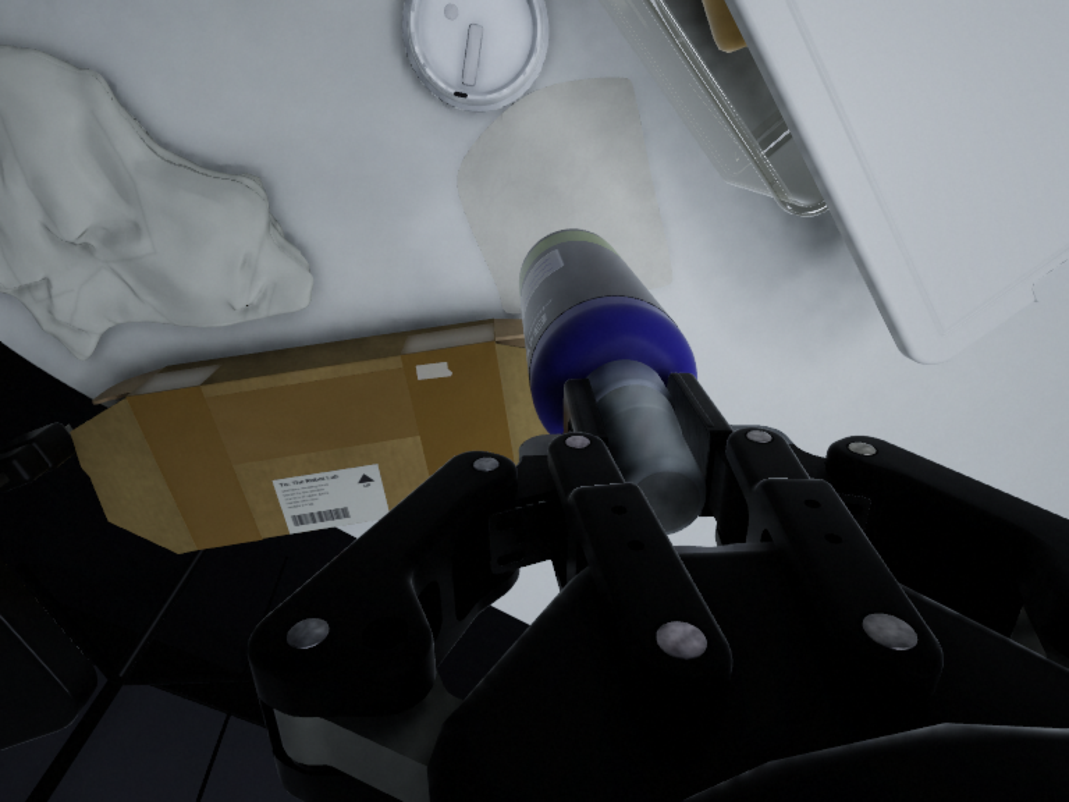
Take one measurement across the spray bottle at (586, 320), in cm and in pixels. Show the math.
Actual span ≈ 4.3 cm
Edges: (525, 346), (651, 294)
Apparent span = sqrt((651 - 525)^2 + (346 - 294)^2) = 136 px
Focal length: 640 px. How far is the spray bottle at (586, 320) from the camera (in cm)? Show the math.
Depth = focal length * actual span / apparent span = 640 * 4.3 / 136 = 20.2 cm
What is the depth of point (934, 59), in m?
0.31
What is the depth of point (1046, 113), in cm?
32.8
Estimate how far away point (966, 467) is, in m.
0.56
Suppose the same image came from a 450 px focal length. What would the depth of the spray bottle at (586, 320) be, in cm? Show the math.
Depth = focal length * actual span / apparent span = 450 * 4.3 / 136 = 14.2 cm
